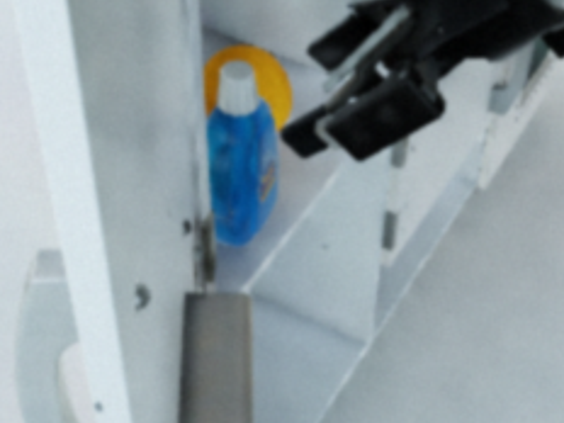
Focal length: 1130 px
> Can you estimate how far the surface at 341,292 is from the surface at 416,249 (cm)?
14.0
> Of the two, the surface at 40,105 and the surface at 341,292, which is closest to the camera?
surface at 40,105
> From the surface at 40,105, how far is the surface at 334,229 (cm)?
73.6
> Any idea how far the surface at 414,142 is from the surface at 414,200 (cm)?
8.1
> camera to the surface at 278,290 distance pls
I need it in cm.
104.4
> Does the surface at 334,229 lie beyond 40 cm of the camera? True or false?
true
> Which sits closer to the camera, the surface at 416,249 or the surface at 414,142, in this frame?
surface at 414,142
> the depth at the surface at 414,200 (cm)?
94.4
